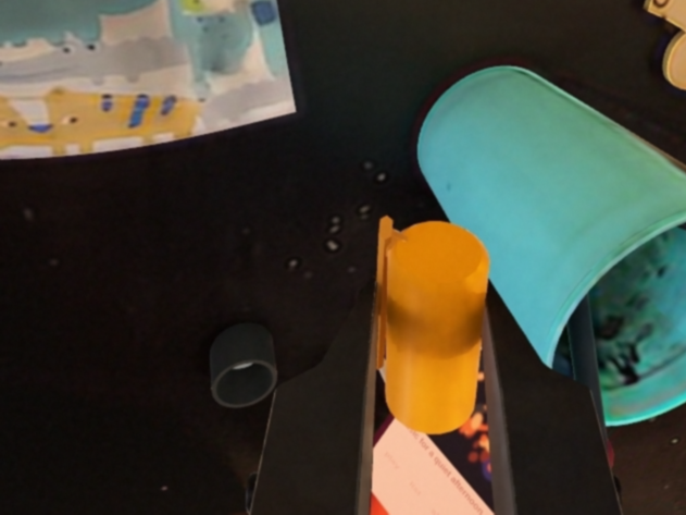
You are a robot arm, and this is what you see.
1. need width of the dark grey hollow cylinder @ 247,381
No need to be exact.
0.02 m
2. How far does the camera sit from the dark grey hollow cylinder @ 247,381?
A: 0.18 m
B: 0.30 m
B
3. What's the distance from my viewpoint to the orange marker cap @ 423,305?
A: 0.07 m
B: 0.12 m
C: 0.04 m
B
